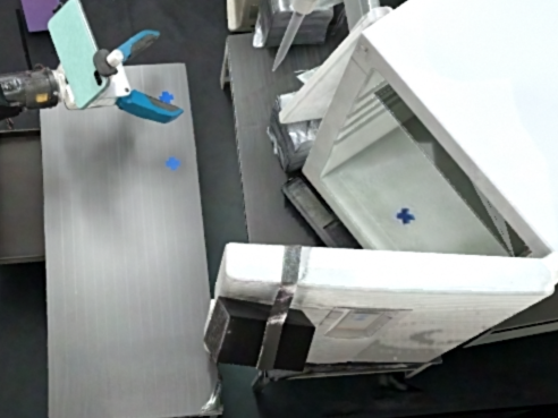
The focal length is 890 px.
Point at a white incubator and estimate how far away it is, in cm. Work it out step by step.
Pixel: (510, 90)
Endpoints: (356, 45), (553, 290)
Span in pixels = sqrt((553 - 356)^2 + (290 - 45)^2) = 314 px
Physical span: about 34.4 cm
Depth = focal length * physical span / span in pixels = 890 * 34.4 / 314 = 97.5 cm
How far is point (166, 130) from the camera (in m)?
1.455
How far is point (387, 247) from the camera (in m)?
1.322
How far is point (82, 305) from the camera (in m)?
1.344
